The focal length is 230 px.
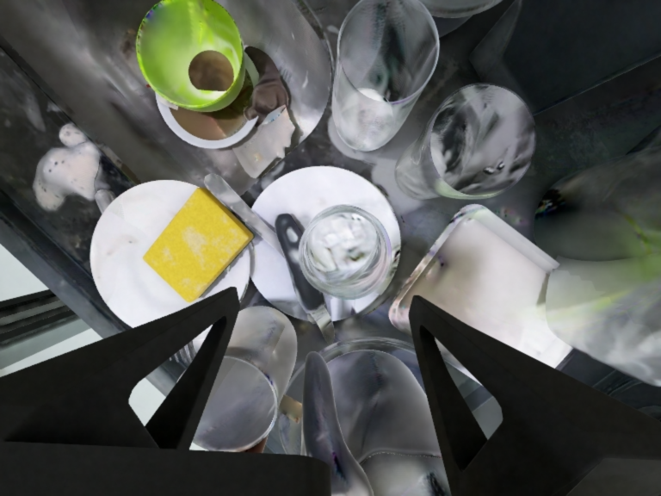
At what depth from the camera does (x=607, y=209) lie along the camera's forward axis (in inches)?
7.62

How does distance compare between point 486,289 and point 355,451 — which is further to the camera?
point 486,289

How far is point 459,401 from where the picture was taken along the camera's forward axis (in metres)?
0.09

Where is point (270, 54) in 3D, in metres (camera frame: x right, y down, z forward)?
(-0.104, -0.335, 0.391)

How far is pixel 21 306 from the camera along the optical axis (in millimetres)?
483

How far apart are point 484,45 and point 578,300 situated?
0.27 metres

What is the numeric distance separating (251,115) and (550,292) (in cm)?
48.5

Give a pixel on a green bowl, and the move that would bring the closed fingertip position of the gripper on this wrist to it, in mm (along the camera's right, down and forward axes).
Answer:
(162, 39), offset (-260, -353, 235)

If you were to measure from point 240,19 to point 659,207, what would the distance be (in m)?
0.57

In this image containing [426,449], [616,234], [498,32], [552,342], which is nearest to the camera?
[426,449]

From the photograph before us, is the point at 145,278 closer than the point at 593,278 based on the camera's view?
No

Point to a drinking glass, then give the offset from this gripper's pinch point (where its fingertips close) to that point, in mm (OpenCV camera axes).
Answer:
(373, 84), offset (48, -200, 121)

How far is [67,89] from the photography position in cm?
30.9

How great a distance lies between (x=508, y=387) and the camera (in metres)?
0.06

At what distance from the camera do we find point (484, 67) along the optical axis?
245mm

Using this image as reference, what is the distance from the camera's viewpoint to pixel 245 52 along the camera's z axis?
393 millimetres

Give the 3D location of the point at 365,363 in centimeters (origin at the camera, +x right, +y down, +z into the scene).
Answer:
(3.9, 12.9, 25.0)

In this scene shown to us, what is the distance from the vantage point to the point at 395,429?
0.17 meters

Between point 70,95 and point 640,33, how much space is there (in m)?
0.58

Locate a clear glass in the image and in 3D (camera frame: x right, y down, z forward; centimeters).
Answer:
[330,238], at (0.1, -1.2, 27.1)
